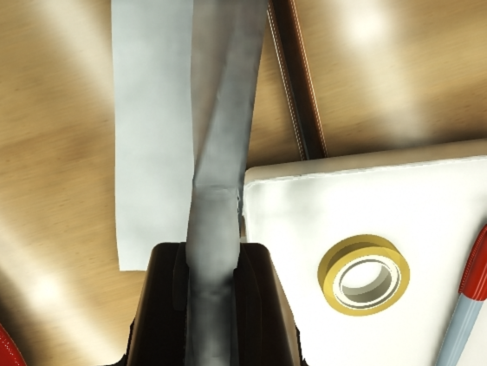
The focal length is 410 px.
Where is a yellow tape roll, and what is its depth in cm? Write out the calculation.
Position in the image: (347, 298)
Edge pixels: (323, 294), (401, 255)
Span in the image = √((401 - 323)² + (294 - 255)²) = 87 px
Real span ≈ 4.4 cm
Depth = focal length × real span / span in the image = 410 × 4.4 / 87 = 20.7 cm
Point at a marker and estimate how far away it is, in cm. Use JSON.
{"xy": [449, 345], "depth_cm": 24.1}
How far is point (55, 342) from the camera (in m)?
0.249
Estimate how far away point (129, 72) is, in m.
0.177
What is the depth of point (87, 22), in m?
0.169
